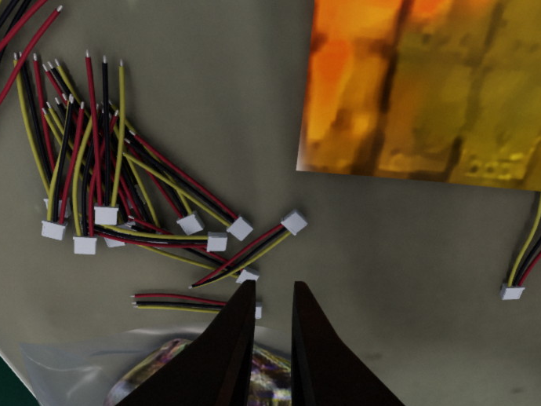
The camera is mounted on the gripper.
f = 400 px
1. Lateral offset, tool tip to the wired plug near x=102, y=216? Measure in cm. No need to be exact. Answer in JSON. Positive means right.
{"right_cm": -5}
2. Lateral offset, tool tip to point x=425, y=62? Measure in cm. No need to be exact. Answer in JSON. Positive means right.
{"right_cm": 4}
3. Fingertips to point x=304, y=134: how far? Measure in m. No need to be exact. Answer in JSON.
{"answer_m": 0.05}
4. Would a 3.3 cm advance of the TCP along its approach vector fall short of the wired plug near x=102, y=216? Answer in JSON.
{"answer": false}
